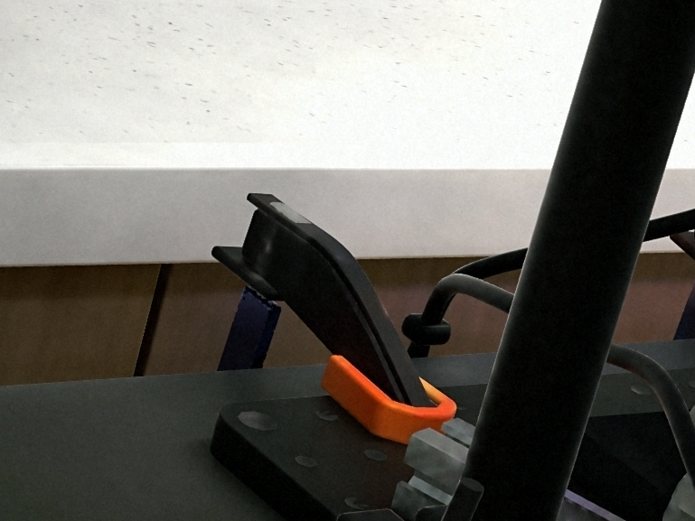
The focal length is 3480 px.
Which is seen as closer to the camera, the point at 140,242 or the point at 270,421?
the point at 270,421

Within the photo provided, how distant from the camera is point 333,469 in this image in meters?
1.004

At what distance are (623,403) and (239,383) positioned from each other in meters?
0.124

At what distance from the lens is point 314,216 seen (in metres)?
1.251

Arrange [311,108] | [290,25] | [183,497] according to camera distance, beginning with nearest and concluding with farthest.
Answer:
[183,497] < [311,108] < [290,25]

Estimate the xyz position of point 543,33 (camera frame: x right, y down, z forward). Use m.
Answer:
(0.082, -0.095, 1.460)

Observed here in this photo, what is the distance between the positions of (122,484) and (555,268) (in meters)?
0.232

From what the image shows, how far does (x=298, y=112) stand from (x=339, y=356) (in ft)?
0.829

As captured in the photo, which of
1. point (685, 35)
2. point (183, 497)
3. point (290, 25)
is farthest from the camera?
point (290, 25)

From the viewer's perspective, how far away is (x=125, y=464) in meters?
1.003

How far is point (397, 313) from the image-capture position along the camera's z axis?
1340 mm

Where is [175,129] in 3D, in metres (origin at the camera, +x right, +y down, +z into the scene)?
(-0.061, -0.047, 1.239)

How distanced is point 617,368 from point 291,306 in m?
0.140

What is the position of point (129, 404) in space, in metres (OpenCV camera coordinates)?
(-0.065, 0.043, 1.041)

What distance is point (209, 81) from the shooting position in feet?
4.251

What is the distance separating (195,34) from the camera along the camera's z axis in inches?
52.86

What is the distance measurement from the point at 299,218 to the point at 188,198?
136 millimetres

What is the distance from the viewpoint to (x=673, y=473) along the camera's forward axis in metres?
0.958

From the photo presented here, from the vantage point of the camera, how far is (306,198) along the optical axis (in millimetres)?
1245

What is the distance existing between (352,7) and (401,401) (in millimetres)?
418

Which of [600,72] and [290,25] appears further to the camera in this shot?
[290,25]

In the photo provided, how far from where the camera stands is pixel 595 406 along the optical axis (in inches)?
43.05

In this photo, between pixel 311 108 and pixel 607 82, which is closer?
pixel 607 82
